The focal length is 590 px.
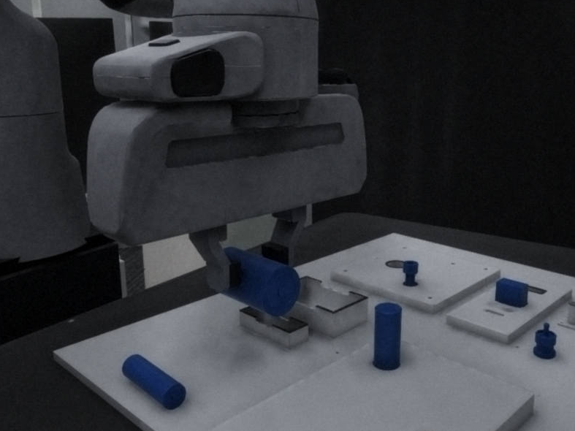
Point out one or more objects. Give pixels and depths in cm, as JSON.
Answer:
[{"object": "thin blue rod", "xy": [162, 394], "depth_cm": 34.1}, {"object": "large blue cylinder", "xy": [261, 291], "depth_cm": 37.2}]

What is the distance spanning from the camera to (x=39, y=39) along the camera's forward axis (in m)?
0.585

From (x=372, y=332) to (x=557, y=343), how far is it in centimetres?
12.9

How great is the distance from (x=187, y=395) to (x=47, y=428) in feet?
0.249

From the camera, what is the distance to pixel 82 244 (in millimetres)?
647

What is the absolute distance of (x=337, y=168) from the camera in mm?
415

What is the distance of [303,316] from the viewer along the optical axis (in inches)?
17.38

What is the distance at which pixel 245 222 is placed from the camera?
5.816 ft

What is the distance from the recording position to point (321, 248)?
0.640 meters

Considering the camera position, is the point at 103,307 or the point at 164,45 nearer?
the point at 164,45

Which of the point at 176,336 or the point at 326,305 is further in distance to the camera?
the point at 326,305

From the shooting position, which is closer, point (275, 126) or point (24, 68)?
point (275, 126)

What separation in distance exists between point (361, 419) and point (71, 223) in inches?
17.11

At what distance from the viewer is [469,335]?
1.380 ft

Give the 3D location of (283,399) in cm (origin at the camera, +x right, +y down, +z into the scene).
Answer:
(-0.2, 10.0, 32.7)

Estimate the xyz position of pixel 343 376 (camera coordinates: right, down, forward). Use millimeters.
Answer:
(33, 94, 347)

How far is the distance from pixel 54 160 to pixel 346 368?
1.327 feet

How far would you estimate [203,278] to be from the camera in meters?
0.562
